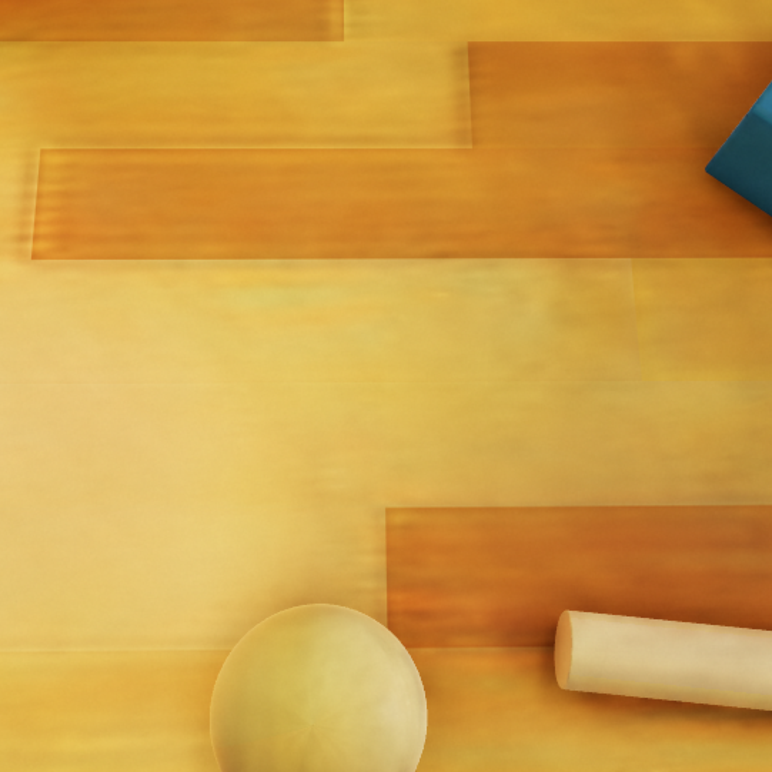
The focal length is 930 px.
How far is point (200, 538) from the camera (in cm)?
20.5
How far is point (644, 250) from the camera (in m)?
0.224
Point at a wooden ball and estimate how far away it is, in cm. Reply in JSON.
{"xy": [327, 669], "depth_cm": 16.1}
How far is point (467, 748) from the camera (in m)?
0.195
